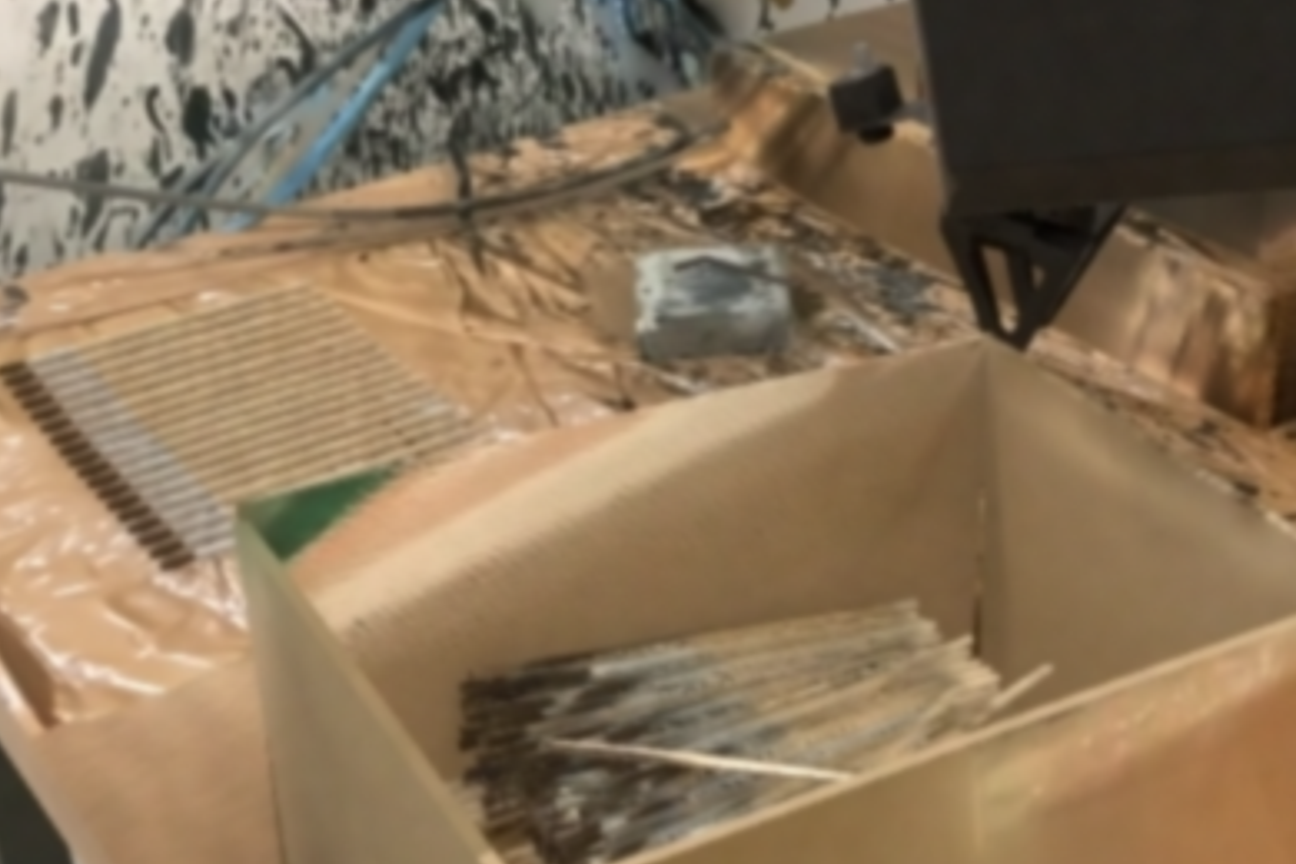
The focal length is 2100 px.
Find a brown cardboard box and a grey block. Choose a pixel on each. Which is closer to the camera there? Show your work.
Brown cardboard box: pixel (1227, 732), depth ≈ 60.0 cm
Grey block: pixel (682, 324), depth ≈ 109.0 cm
Depths: 60.0 < 109.0
Closer: brown cardboard box
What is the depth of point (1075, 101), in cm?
60.1
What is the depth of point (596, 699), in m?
0.725
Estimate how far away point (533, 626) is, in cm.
73.7
